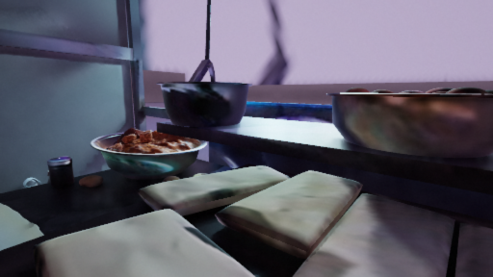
how long is the large dark pot at <224, 102>
1) 10.6 centimeters
2) 19.1 centimeters
Answer: 2) 19.1 centimeters
narrower than 20 centimeters, the large dark pot at <224, 102>?
1) Yes
2) No
Answer: 1) Yes
From the camera, how far is the metal food bowl at <149, 167>?
1) 25.2 centimeters
2) 118.5 centimeters
3) 70.7 centimeters
4) 42.2 centimeters
Answer: 3) 70.7 centimeters
ok so the packet at <309, 212> and the large dark pot at <224, 102>, which one is further away from the camera in this shot
1) the large dark pot
2) the packet
Answer: 1) the large dark pot
